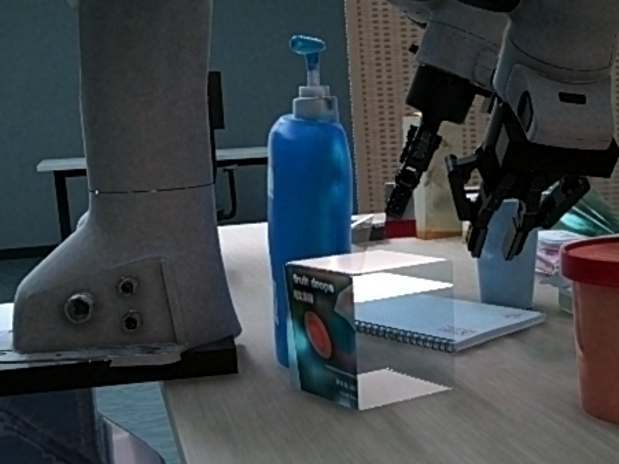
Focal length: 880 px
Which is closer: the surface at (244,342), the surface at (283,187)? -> surface at (283,187)
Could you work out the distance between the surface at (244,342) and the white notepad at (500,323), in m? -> 0.248
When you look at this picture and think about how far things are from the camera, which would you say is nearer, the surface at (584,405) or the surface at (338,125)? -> surface at (584,405)
